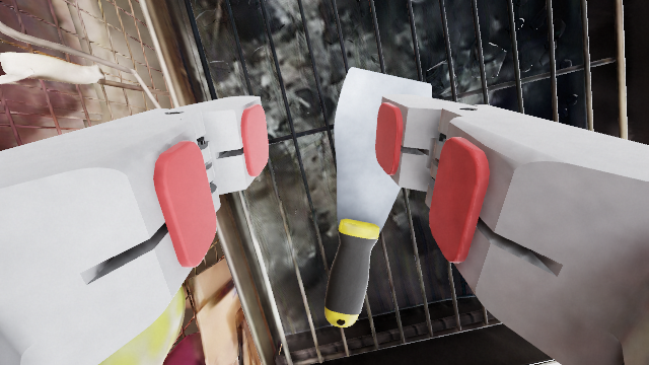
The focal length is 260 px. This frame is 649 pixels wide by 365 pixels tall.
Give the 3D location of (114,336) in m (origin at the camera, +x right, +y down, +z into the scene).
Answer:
(-0.041, 0.030, 0.050)

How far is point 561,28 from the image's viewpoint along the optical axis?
227 millimetres

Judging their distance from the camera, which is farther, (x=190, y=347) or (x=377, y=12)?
(x=190, y=347)

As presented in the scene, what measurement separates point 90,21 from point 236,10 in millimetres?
1165

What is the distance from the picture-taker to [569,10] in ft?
0.738

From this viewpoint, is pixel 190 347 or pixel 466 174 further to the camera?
pixel 190 347

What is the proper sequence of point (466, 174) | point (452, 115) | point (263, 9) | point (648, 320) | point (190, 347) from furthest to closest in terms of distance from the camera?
point (190, 347), point (263, 9), point (452, 115), point (466, 174), point (648, 320)

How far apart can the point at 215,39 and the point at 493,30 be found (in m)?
0.248

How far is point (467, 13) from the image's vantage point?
0.226 m

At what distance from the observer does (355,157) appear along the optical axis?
0.203m

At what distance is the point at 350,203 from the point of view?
20.6 cm

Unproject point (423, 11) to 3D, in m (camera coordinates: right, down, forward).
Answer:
(0.086, -0.149, 0.224)

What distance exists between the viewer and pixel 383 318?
280mm

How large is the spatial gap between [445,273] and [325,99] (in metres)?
0.220

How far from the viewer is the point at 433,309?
275 millimetres

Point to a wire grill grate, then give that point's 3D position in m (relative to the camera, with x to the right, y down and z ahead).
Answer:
(619,21), at (0.220, -0.120, 0.192)

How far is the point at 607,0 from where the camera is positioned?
0.210 metres

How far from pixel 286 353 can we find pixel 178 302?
311mm
